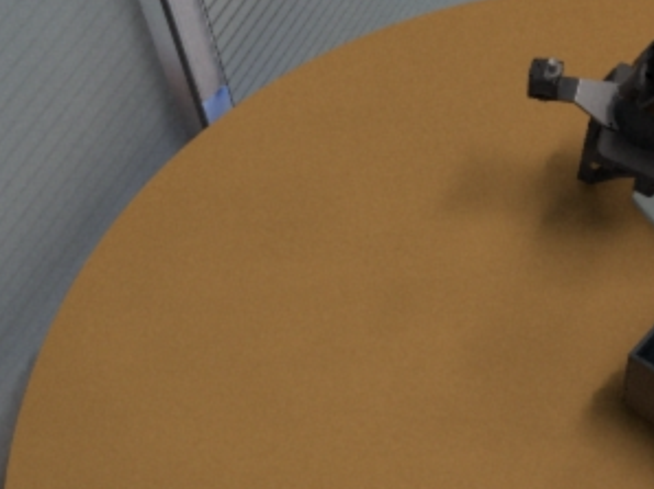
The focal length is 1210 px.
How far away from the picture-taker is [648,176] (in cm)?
101.3

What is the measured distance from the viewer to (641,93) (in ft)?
3.22

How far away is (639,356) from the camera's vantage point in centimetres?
94.4

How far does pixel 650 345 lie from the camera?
3.107 ft

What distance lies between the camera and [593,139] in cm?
103.9

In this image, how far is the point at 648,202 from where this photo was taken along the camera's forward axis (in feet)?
3.60
